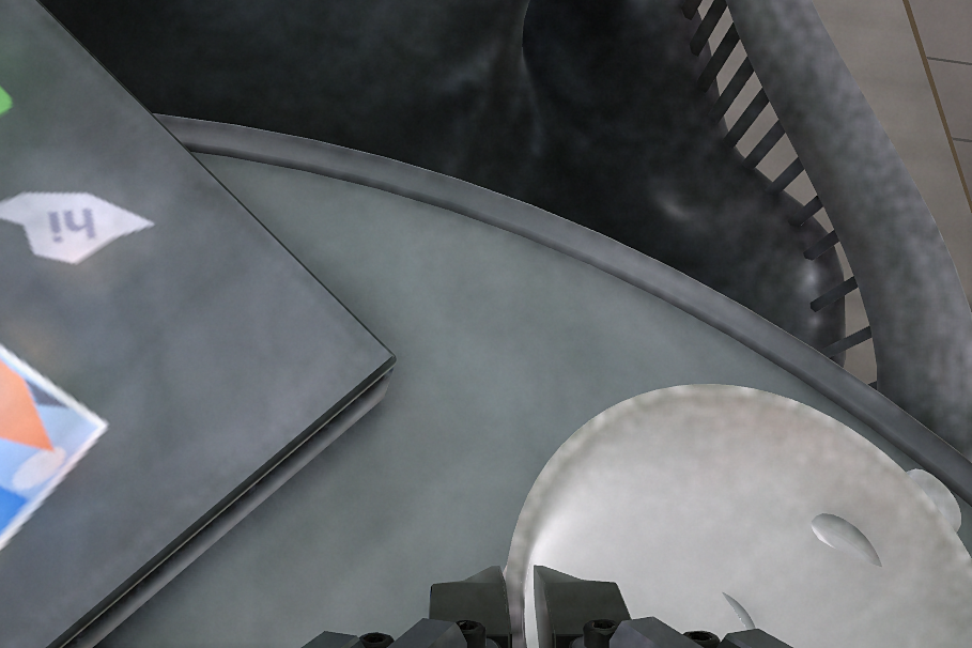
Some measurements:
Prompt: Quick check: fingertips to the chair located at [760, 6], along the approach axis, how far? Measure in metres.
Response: 0.277 m.

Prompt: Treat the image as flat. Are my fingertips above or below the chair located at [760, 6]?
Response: Below.

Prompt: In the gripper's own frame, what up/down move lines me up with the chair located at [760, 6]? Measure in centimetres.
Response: Up by 16.4 cm.

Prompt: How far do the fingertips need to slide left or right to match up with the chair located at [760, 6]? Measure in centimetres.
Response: Right by 11.9 cm.

